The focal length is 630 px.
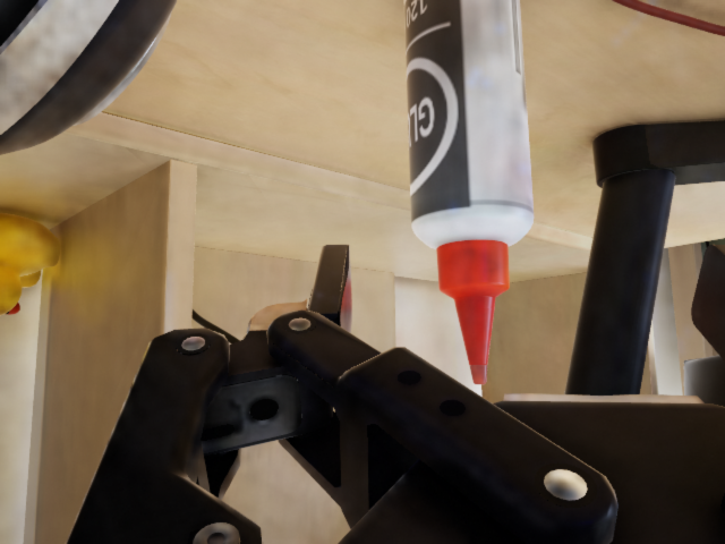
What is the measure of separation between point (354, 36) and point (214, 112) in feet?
0.365

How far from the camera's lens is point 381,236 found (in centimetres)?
59.6

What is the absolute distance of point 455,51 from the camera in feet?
0.686

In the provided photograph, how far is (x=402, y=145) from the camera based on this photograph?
411 millimetres

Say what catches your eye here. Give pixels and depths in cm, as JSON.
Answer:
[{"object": "black monitor stand", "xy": [622, 252], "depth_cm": 37.1}, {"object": "white bottle", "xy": [448, 78], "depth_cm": 20.9}]

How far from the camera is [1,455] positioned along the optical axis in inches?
21.32

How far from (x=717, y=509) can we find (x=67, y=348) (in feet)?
1.604

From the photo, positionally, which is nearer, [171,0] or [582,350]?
[171,0]

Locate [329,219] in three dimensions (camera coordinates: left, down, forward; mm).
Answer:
(28, -44, 529)

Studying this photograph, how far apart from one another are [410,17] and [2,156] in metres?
0.273

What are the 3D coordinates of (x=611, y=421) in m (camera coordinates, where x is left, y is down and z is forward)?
(-0.036, 0.022, 0.093)

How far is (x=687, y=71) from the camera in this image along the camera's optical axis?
0.317 metres

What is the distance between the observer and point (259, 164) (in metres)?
0.416

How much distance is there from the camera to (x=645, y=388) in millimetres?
750

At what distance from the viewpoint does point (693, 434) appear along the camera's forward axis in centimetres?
9.0

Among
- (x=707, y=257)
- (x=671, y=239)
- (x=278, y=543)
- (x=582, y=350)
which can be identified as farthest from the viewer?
(x=671, y=239)

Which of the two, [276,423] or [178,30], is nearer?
[276,423]

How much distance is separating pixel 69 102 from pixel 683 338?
4.584ft
